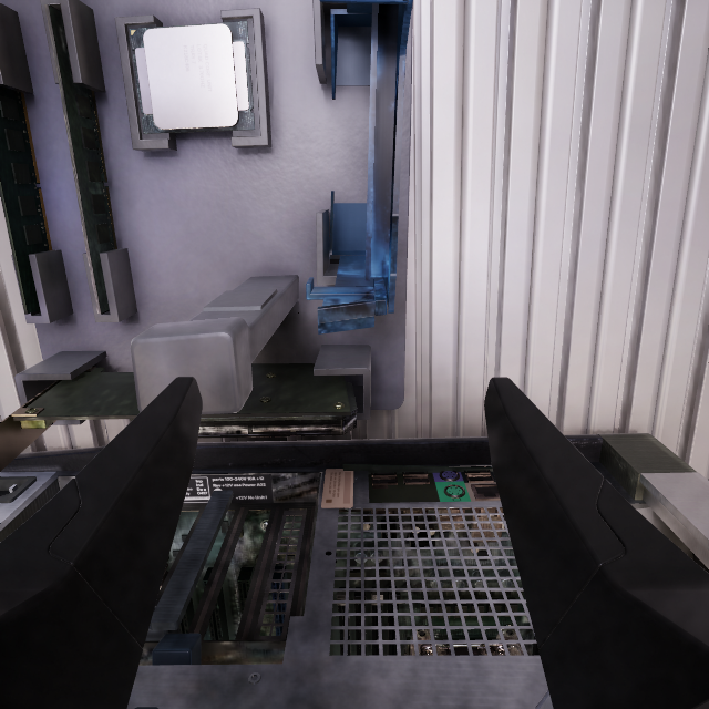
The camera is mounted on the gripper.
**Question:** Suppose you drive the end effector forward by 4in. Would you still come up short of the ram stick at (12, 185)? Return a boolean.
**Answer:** True

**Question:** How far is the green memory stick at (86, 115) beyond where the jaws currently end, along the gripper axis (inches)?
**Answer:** 6.6in.

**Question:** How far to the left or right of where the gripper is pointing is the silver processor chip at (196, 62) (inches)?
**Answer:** 2.8in left.

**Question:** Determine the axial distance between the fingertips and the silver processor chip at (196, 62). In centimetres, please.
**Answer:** 17.8cm.

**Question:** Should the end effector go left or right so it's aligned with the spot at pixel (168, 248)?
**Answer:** Left.

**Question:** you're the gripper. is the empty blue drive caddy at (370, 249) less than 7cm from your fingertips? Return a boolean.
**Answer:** True

